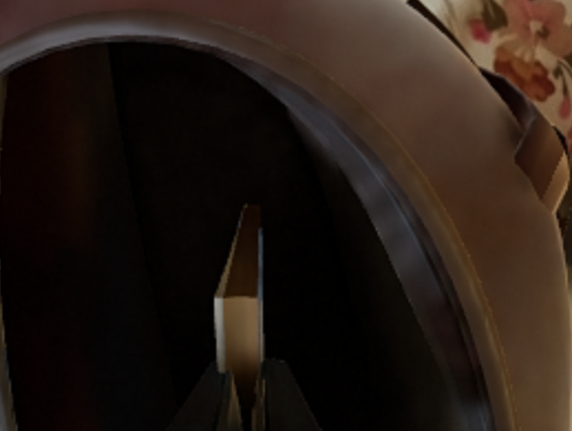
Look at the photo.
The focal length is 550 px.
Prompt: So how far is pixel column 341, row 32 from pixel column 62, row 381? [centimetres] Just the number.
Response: 9.7

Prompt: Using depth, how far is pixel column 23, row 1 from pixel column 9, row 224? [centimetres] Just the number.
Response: 4.2

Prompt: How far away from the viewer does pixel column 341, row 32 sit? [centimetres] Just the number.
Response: 7.4

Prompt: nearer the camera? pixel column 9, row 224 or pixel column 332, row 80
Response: pixel column 332, row 80

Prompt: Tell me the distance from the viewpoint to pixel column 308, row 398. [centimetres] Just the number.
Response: 26.5

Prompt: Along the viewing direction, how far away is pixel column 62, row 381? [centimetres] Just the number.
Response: 11.7

